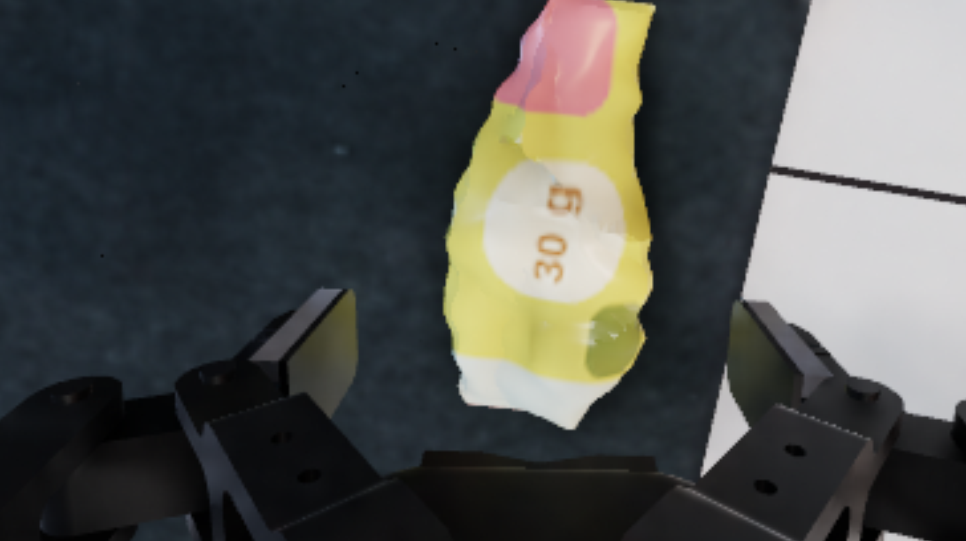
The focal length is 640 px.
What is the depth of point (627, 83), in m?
0.19
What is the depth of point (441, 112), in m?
0.20
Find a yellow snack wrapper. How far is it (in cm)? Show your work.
Pixel: (532, 306)
Endpoints: (454, 206), (647, 214)
Size in the image = √((647 - 454)² + (214 - 206)²) = 193 px
True size ≈ 5.9 cm
Depth = focal length · true size / size in the image = 640 · 5.9 / 193 = 19.6 cm
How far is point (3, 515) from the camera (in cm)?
7.1
